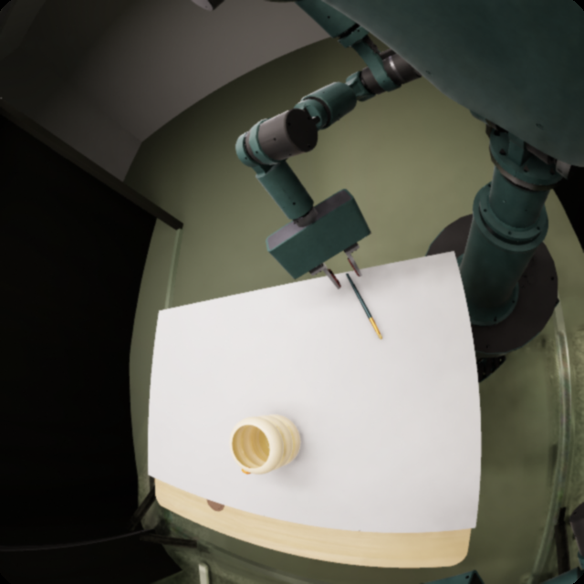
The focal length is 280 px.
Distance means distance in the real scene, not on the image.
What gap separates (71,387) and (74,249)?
949 mm

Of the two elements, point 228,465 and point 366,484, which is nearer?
point 366,484

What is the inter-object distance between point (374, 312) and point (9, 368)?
6.131 feet

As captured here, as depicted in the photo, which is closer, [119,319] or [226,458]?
[226,458]

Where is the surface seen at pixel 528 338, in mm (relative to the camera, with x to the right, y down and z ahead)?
(701, 139, 611)

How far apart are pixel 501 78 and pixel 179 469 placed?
0.858 meters

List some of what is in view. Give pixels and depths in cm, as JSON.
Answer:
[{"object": "cream stacked ring pot", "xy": [265, 451], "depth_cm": 49.3}]

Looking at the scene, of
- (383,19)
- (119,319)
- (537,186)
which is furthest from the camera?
(119,319)

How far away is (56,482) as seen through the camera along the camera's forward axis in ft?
3.051

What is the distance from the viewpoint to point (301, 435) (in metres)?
0.476

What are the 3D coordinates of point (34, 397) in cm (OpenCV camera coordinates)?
(-151.9, 62.1, 106.2)

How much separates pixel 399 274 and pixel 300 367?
25.7cm

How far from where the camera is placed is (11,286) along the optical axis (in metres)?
1.081

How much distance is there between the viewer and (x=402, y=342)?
45.1 cm

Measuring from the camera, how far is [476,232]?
0.446 meters

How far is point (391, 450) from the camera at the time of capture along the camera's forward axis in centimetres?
39.6

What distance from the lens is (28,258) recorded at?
3.959ft

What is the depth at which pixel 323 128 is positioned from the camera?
368 mm
